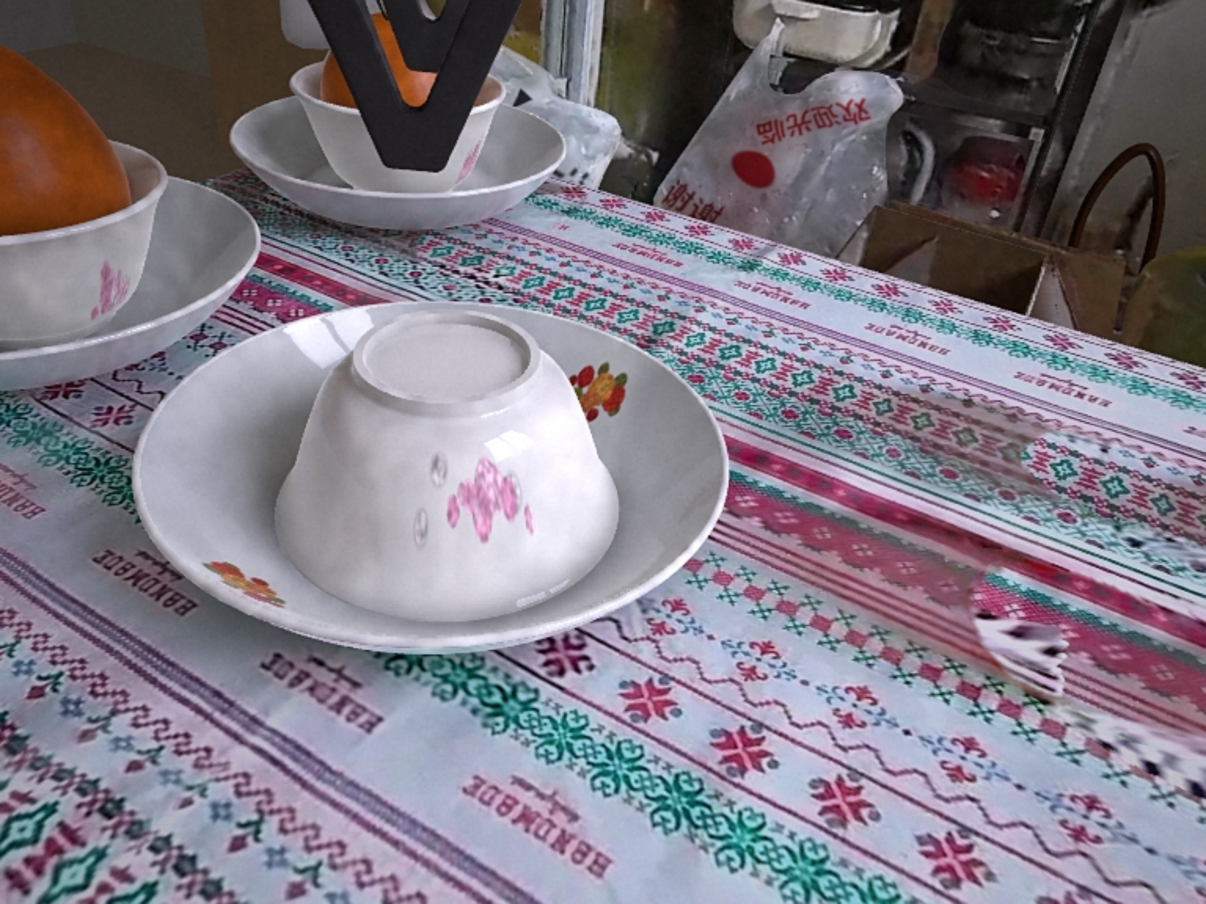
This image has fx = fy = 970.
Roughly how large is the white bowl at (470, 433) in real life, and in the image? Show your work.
Physical size ≈ 9.9 cm
Edge pixels: (309, 415), (613, 535)
Size in the image = √((613 − 309)² + (535 − 415)²) = 327 px
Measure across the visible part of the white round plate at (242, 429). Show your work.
Physical size ≈ 17.4 cm
Edge pixels: (131, 477), (728, 477)
Size in the image = 728 − 131 = 597 px
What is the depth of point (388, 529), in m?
0.269
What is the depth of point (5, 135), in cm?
32.6
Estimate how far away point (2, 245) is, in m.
0.321
